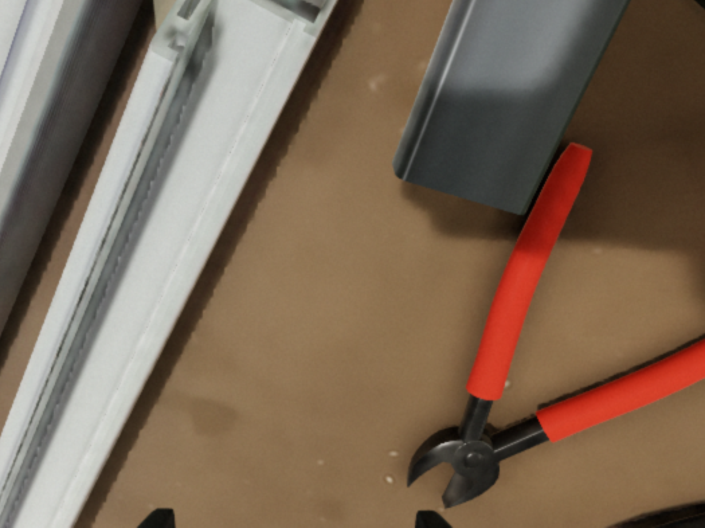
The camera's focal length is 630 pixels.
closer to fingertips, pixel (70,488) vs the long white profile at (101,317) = long white profile at (101,317)
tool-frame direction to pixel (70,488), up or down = down
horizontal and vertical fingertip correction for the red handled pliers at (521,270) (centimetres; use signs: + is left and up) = [-7.5, +0.0]
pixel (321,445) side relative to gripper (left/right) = right
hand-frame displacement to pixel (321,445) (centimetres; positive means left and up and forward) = [-1.2, -8.7, +13.6]
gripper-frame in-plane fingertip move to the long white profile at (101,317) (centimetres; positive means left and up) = [+6.2, -1.4]
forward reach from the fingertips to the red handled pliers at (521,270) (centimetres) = 11.2
